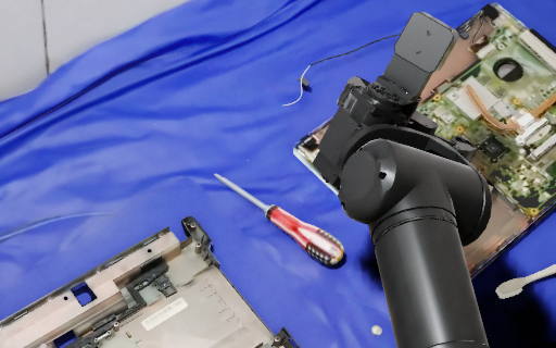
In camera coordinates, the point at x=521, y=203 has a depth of 1.69 m.
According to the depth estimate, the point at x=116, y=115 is 1.73 m from the camera.
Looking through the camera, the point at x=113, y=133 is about 1.72 m away.
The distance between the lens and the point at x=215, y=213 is 1.67 m.
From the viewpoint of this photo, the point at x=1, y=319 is 1.57 m away.
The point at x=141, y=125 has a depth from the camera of 1.72 m.
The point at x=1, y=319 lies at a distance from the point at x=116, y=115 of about 0.28 m.
